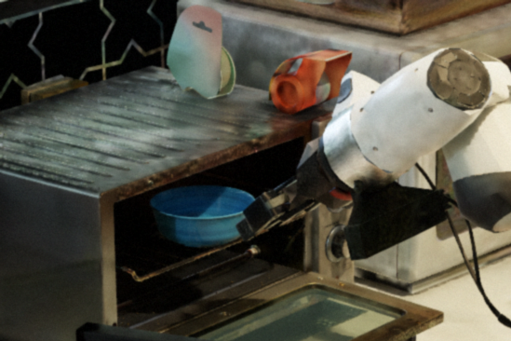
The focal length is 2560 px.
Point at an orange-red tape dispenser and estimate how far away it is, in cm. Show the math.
Pixel: (293, 88)
Edge pixels: (269, 94), (348, 65)
Apparent span = √((348 - 269)² + (94 - 65)²) = 84 px
True span ≈ 9.6 cm
Distance from the camera = focal length × true span / apparent span = 2560 × 9.6 / 84 = 292.6 cm
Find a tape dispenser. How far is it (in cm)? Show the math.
Pixel: (194, 58)
Edge pixels: (186, 9), (209, 98)
Apparent span = √((209 - 186)² + (98 - 9)²) = 92 px
True span ≈ 10.7 cm
Distance from the camera = focal length × true span / apparent span = 2560 × 10.7 / 92 = 297.7 cm
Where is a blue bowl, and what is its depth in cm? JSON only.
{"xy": [213, 224], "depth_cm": 277.2}
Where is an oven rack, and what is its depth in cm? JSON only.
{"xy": [217, 247], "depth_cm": 279.3}
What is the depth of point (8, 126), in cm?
287.1
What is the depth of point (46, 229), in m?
2.707
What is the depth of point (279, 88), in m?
2.925
